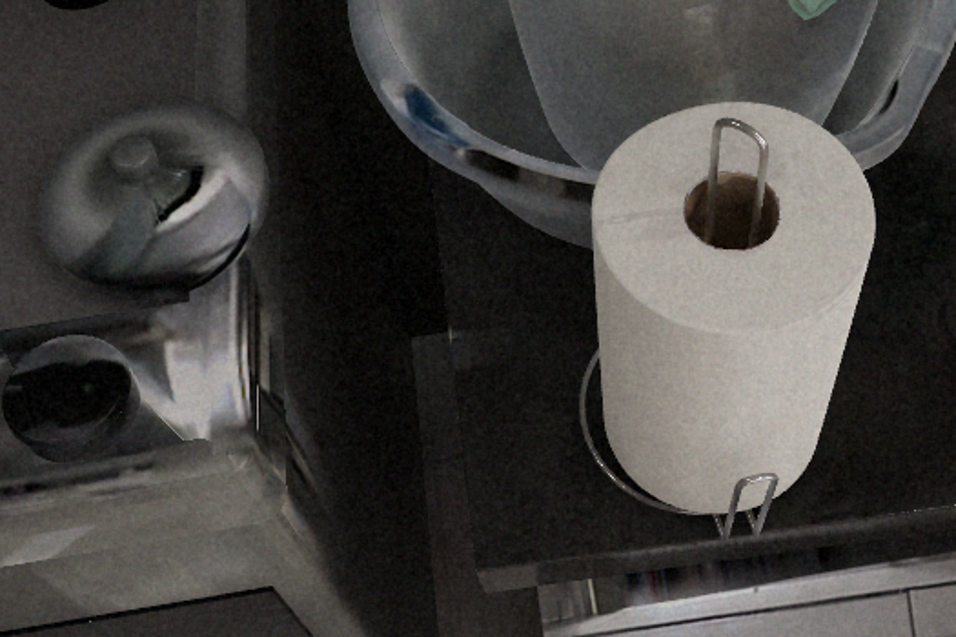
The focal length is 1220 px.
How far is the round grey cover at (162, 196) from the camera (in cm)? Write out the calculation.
Actual span ~ 14.5 cm
Opposite edges: (49, 253), (262, 147)
Span in pixels = sqrt((262 - 49)**2 + (253 - 147)**2) = 238 px
Distance from the camera = focal length * actual span / span in pixels = 1220 * 14.5 / 238 = 74.3 cm
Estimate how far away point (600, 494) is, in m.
0.69
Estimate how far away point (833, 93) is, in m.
0.73
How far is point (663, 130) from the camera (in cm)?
56.4
